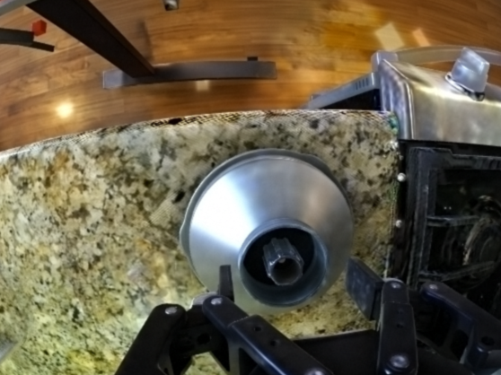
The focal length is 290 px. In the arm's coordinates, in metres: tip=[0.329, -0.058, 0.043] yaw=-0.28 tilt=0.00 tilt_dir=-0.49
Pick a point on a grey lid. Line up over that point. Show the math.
Grey lid: at (262, 205)
Where the gripper would land: (284, 260)
Gap right in the image ≈ -0.013 m
Gap up in the image ≈ 0.036 m
Image right, in the arm's axes = (cos(yaw), sin(yaw)) = (cos(-0.28), sin(-0.28)) = (0.961, -0.276)
Image up, in the arm's axes = (-sin(yaw), cos(yaw)) = (0.276, 0.961)
Move = gap right × image right + gap up × image up = -0.013 × (0.961, -0.276) + 0.036 × (0.276, 0.961) = (-0.003, 0.038) m
New position = tip + move = (0.329, -0.058) + (-0.003, 0.038) = (0.326, -0.020) m
Length of the move = √((-0.003)² + 0.038²) = 0.038 m
Lined up before the move (within 0.02 m)? 0.038 ≥ 0.02, so no
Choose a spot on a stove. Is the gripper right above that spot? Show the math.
Stove: at (415, 213)
Where the gripper would land: (284, 260)
Gap right in the image ≈ 0.132 m
Gap up in the image ≈ 0.015 m
Image right, in the arm's axes = (cos(yaw), sin(yaw)) = (cos(-0.28), sin(-0.28)) = (0.961, -0.276)
Image up, in the arm's axes = (-sin(yaw), cos(yaw)) = (0.276, 0.961)
Move = gap right × image right + gap up × image up = 0.132 × (0.961, -0.276) + 0.015 × (0.276, 0.961) = (0.131, -0.022) m
New position = tip + move = (0.329, -0.058) + (0.131, -0.022) = (0.460, -0.080) m
Length of the move = √(0.131² + (-0.022)²) = 0.133 m
Lined up (within 0.02 m)? 0.133 ≥ 0.02, so no
